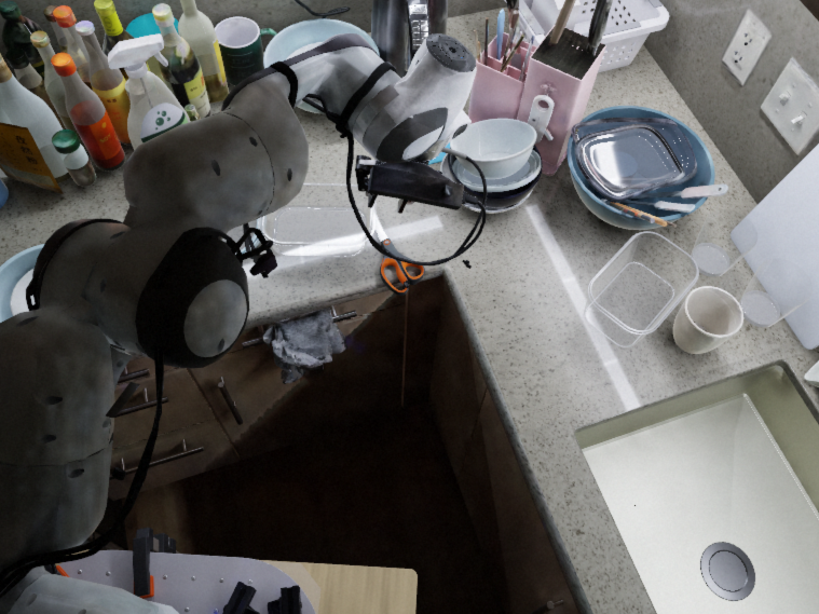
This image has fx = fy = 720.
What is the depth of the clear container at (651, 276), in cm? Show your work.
Real size ≈ 20.0 cm
Opposite edges: (600, 332), (675, 244)
Apparent size = sqrt((675 - 600)^2 + (332 - 244)^2) = 116 px
Distance = focal length * real size / apparent size = 720 * 20.0 / 116 = 124.1 cm
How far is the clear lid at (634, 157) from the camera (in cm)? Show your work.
Real size ≈ 16.8 cm
Opposite edges: (582, 175), (669, 146)
Apparent size = sqrt((669 - 582)^2 + (175 - 146)^2) = 92 px
Distance = focal length * real size / apparent size = 720 * 16.8 / 92 = 131.5 cm
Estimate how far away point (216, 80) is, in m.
1.368
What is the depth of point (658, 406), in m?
1.180
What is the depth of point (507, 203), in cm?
126.2
